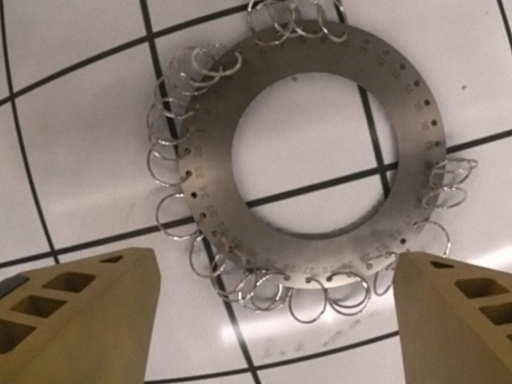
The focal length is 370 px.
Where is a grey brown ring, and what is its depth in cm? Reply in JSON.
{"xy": [406, 191], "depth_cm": 18.6}
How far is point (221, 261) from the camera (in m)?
0.194
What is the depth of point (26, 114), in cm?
18.1
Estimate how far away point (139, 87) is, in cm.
18.1
